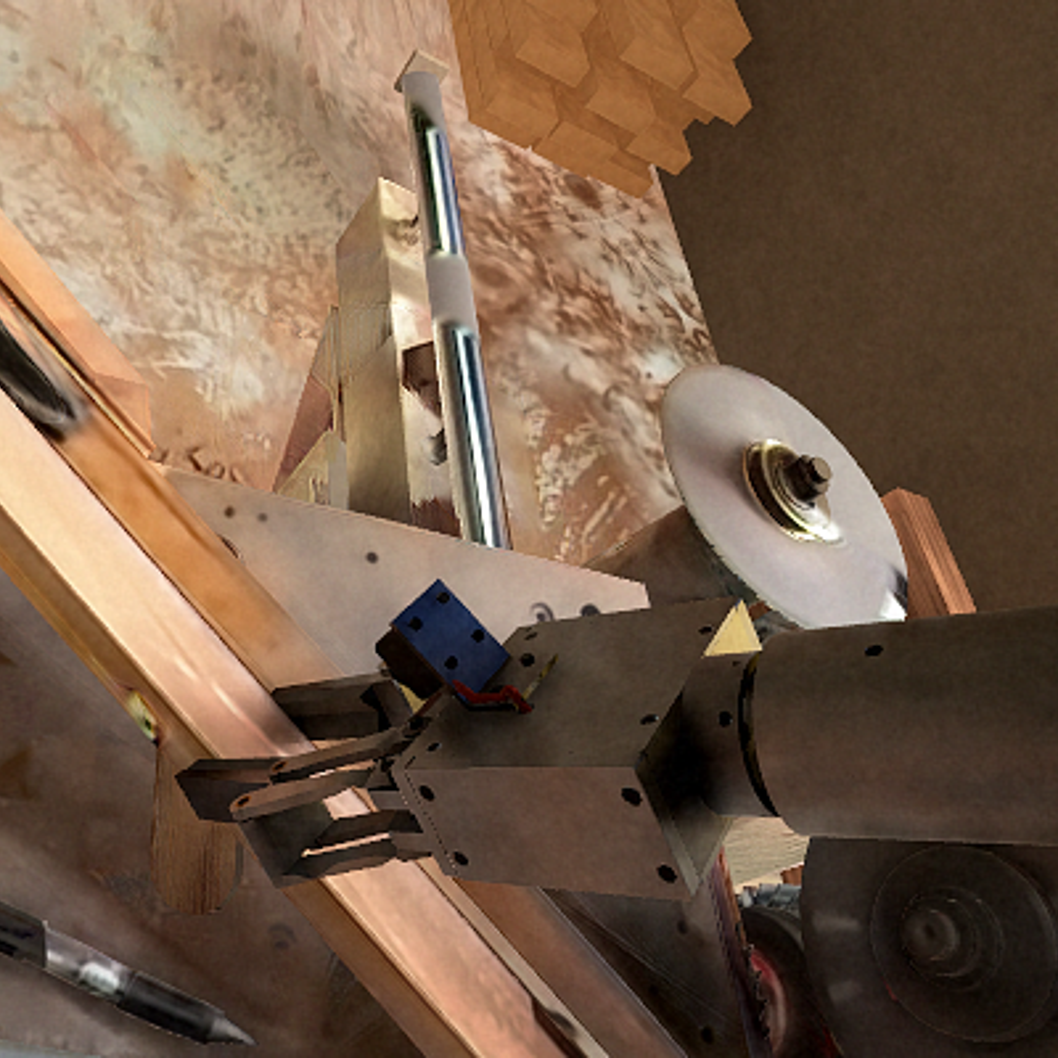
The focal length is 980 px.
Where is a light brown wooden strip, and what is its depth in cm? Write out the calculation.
Pixel: (125, 638)
Edges: (42, 614), (131, 536)
Apparent size = sqrt((131 - 42)^2 + (614 - 536)^2) = 118 px
Physical size: about 4.7 cm
Depth = focal length * physical size / apparent size = 980 * 4.7 / 118 = 39.0 cm
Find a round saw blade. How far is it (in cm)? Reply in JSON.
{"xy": [786, 488], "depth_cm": 74.7}
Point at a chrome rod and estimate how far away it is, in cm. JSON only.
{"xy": [469, 408], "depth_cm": 79.3}
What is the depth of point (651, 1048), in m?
0.42
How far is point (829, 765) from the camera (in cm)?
21.6
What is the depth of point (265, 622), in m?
0.43
